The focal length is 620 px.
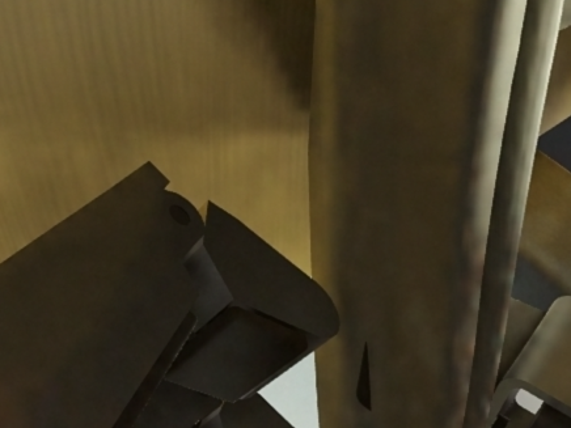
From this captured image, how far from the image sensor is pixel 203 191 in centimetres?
32.5

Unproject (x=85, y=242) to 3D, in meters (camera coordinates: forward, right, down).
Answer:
(0.075, -0.025, 0.004)

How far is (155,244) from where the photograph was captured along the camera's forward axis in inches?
3.32

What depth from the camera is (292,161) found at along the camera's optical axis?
0.36 metres

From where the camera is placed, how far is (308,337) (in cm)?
9.9

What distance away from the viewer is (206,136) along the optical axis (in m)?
0.30

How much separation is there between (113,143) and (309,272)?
22.5 centimetres

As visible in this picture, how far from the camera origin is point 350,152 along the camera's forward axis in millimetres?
76

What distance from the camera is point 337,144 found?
0.08 metres

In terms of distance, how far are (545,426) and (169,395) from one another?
63 millimetres

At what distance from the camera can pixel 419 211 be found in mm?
60

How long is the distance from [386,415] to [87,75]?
191 millimetres

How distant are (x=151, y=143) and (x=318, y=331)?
0.20 m

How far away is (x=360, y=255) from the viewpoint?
8.4 cm

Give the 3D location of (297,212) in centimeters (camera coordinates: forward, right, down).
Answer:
(39.5, 0.8, -0.1)

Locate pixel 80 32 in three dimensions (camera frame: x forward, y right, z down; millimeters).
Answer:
(220, -80, -68)
